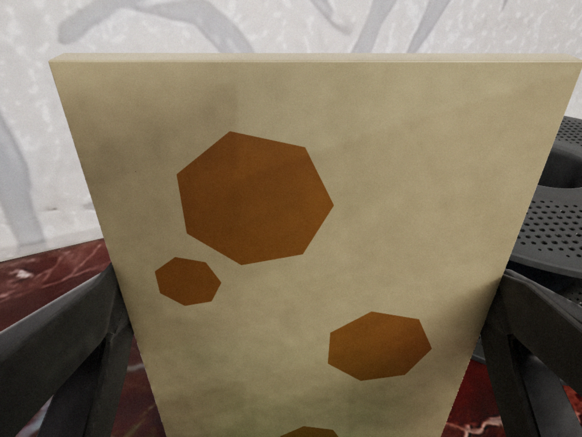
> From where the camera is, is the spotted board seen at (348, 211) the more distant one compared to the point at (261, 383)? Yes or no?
no
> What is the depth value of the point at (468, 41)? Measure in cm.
Approximately 39.7 centimeters.
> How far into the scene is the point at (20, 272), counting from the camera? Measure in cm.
25.4 centimeters from the camera.
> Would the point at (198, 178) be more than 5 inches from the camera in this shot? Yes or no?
no
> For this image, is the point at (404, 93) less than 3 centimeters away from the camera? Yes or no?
no
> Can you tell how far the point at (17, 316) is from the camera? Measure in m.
The point at (17, 316) sits about 0.225 meters away.
